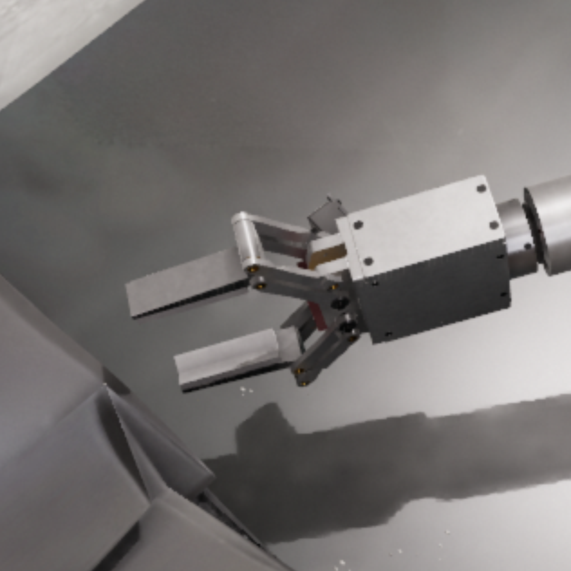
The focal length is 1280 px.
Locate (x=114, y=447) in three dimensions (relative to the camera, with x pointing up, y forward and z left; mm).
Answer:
(-85, 665, 90)

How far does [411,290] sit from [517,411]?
0.627 feet

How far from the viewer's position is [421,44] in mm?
977

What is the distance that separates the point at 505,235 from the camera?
26.06 inches

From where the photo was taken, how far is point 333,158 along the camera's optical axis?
0.937m

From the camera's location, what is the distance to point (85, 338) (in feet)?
2.898

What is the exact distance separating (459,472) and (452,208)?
220mm

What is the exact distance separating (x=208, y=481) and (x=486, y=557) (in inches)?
8.57

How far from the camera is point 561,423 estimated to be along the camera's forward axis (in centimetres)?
83.5

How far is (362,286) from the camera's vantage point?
67.3cm

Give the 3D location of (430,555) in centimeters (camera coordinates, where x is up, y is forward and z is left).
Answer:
(-16.9, 80.0, -9.1)

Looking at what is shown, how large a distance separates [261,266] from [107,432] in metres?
0.123

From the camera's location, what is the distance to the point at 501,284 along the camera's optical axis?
0.705 metres

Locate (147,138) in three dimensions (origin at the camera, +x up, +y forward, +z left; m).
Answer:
(0.109, 0.955, 0.103)

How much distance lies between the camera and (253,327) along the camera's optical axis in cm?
87.9

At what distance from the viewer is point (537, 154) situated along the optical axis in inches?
36.52
